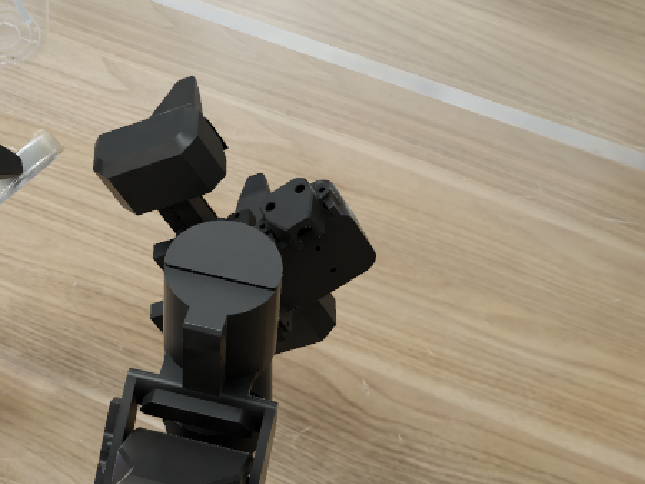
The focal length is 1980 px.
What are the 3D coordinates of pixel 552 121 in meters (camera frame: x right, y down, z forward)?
(0.169, -0.089, 1.460)

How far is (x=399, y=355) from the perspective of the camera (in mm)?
1317

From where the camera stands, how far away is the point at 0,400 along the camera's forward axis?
4.180ft

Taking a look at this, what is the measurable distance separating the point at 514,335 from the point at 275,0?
35.3cm

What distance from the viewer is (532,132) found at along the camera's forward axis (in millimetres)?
1451

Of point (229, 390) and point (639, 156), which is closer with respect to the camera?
point (229, 390)

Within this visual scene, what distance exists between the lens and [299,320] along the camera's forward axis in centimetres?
111.7

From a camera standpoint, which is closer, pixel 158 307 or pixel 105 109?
pixel 158 307

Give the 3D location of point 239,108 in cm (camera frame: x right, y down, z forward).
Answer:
(-6.1, -9.8, 144.9)

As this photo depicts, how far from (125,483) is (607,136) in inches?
25.94

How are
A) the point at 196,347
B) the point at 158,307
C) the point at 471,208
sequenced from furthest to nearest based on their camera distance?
the point at 471,208 → the point at 158,307 → the point at 196,347

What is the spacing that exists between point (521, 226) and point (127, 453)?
1.704 feet

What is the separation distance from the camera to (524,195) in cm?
141.2

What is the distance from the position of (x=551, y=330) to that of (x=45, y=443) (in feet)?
1.141

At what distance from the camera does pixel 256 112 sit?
1.447 meters

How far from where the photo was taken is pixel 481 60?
1.494 m

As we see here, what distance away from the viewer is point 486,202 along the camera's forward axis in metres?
1.406
